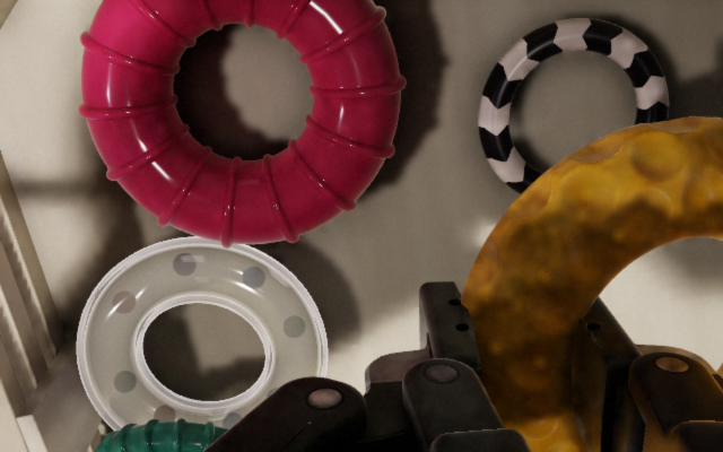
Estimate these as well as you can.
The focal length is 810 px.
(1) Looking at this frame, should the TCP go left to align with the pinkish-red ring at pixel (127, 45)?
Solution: Yes.
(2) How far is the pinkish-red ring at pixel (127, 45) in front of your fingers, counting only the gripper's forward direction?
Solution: 7.5 cm.
